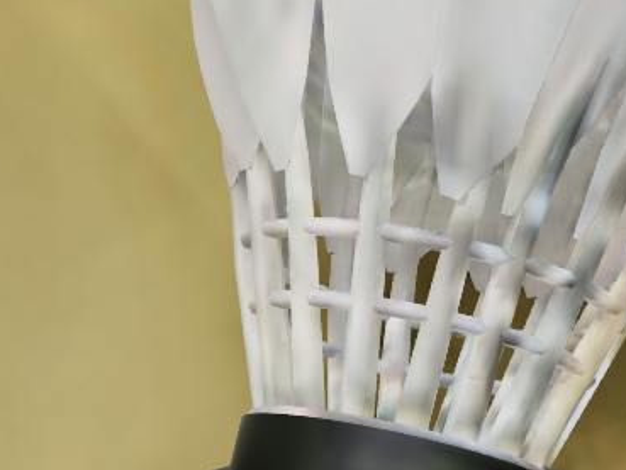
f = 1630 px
Looking at this photo, what's the depth of the spot at pixel column 348, row 442?
a) 2.7 centimetres
b) 1.2 centimetres
c) 12.8 centimetres
d) 5.8 centimetres
c
Could you estimate how far the spot at pixel column 307, row 326 is from the camera?
a) 60.2 centimetres
b) 28.2 centimetres
c) 6.2 centimetres
d) 13.2 centimetres
d
distance from camera to the spot at pixel column 558, row 136?
a) 4.2 centimetres
b) 7.3 centimetres
c) 12.6 centimetres
c
How far is the spot at pixel column 352, row 29 from where the picture was taken?
a) 12.8 centimetres
b) 6.0 centimetres
c) 2.8 centimetres
a
